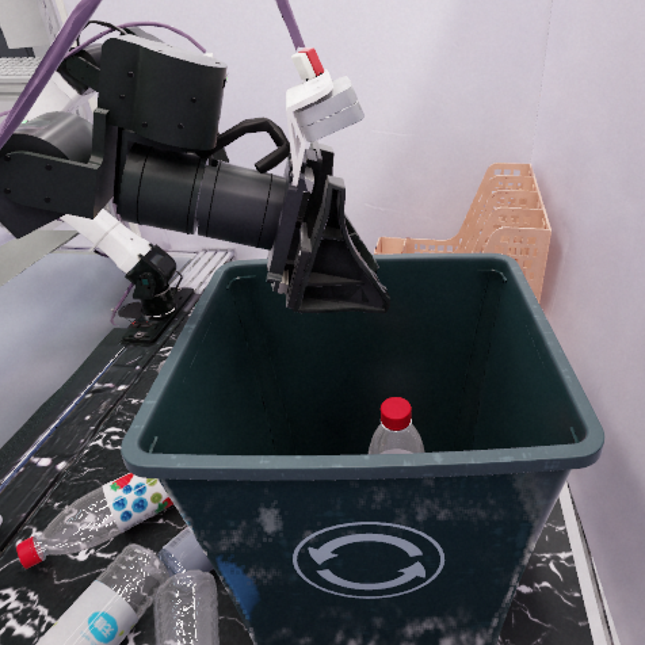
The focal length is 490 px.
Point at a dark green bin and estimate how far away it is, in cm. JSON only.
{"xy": [427, 565], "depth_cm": 38.3}
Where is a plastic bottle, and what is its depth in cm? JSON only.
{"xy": [195, 641], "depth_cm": 47.8}
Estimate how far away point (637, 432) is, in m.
0.527
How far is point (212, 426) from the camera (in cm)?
43.3
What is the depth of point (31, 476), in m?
0.722
